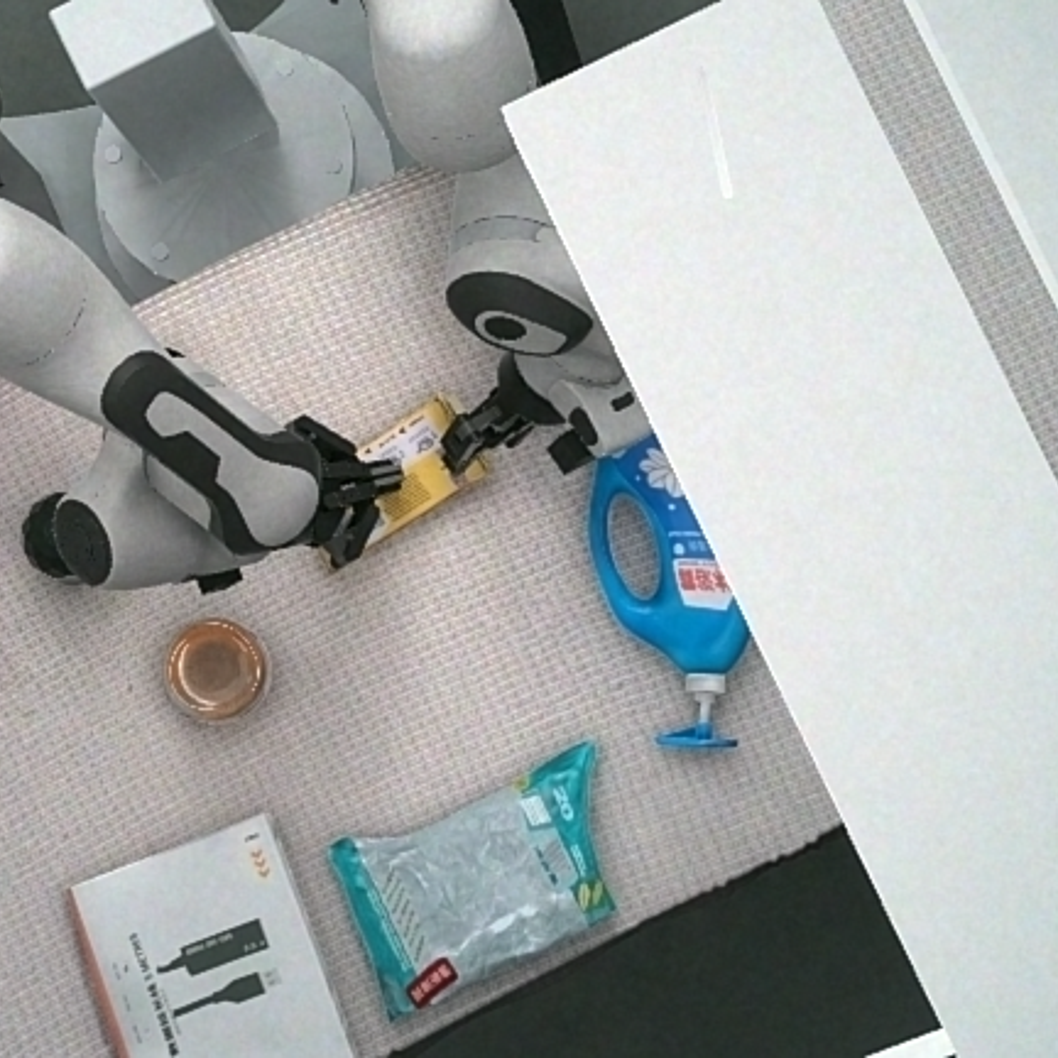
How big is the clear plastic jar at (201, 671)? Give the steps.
True size: about 8.7 cm
Opposite edges: (162, 671), (271, 671)
Size in pixels = 271 - 162 = 109 px
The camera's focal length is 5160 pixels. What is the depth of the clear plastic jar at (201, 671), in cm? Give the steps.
Depth = focal length * true size / size in pixels = 5160 * 8.7 / 109 = 411.9 cm
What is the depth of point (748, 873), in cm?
411.2
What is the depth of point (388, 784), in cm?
415.6
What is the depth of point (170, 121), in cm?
444.2
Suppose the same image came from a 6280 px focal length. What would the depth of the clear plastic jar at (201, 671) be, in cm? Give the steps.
Depth = focal length * true size / size in pixels = 6280 * 8.7 / 109 = 501.2 cm
